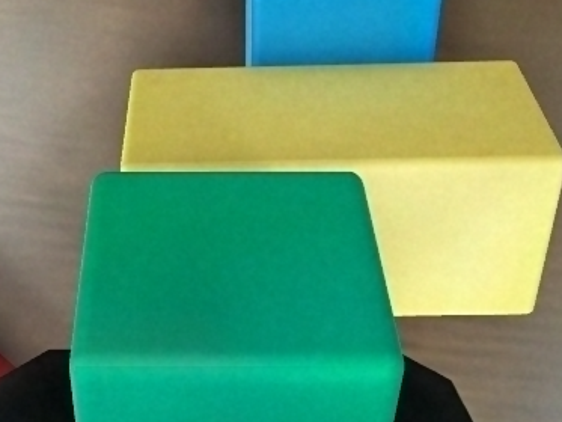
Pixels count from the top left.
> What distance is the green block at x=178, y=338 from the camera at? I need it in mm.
Approximately 89 millimeters.
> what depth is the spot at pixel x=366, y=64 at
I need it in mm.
Approximately 161 millimeters.
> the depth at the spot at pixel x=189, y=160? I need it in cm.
Approximately 13.7 centimeters.
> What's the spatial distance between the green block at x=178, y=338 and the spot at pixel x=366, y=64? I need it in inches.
Approximately 3.3 inches.
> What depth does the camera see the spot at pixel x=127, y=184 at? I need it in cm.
Approximately 10.6 centimeters.
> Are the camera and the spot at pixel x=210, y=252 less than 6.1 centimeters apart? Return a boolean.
False
